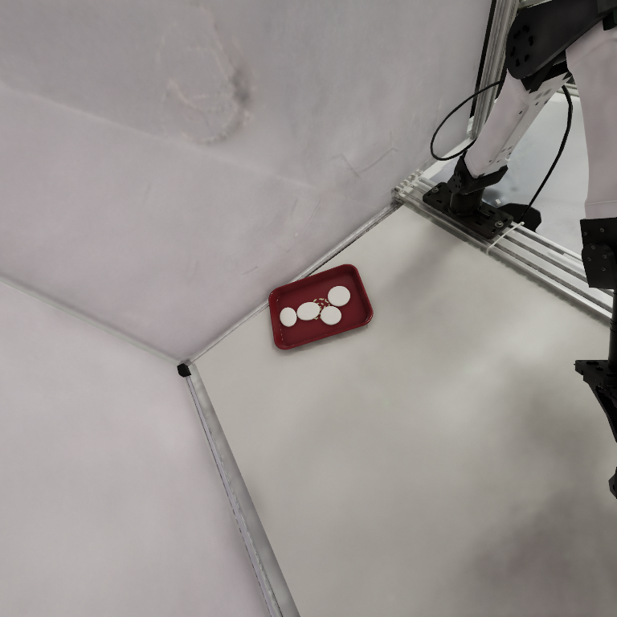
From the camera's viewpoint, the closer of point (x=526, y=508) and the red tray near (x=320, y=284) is point (x=526, y=508).
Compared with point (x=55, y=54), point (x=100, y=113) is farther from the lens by 5.0 cm.
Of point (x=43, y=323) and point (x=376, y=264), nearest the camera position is point (x=43, y=323).
